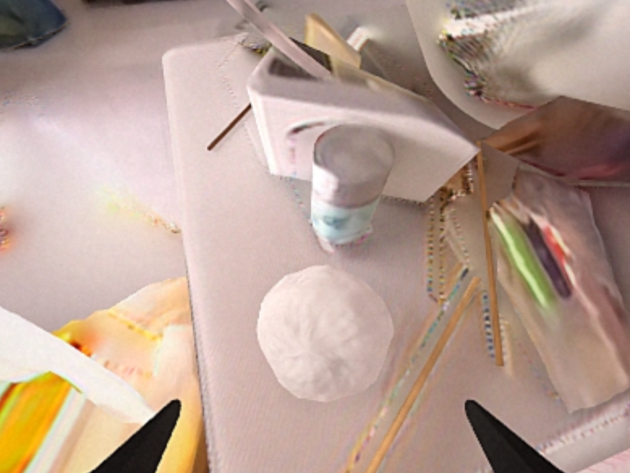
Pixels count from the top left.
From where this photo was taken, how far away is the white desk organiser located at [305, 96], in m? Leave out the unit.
0.17

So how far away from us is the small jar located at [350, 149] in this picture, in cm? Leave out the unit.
15

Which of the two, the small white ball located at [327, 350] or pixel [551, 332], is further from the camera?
pixel [551, 332]

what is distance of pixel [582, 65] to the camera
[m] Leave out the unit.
0.16

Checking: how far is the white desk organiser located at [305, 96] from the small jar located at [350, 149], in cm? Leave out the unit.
5

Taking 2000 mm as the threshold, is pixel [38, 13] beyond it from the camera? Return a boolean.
False

